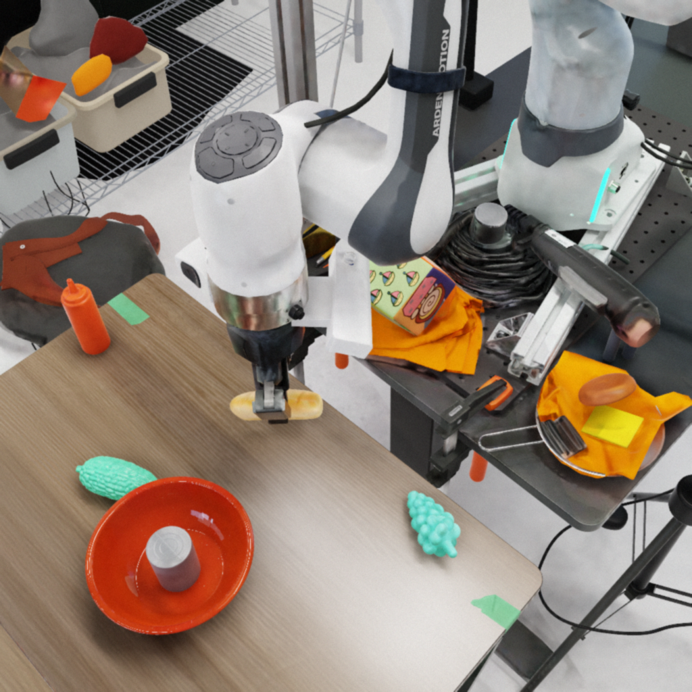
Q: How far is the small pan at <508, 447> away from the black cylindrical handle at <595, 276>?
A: About 22.7 cm
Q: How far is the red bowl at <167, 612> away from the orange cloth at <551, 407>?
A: About 45.1 cm
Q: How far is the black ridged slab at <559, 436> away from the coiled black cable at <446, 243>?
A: About 28.0 cm
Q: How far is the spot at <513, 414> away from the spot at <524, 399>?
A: About 2.7 cm
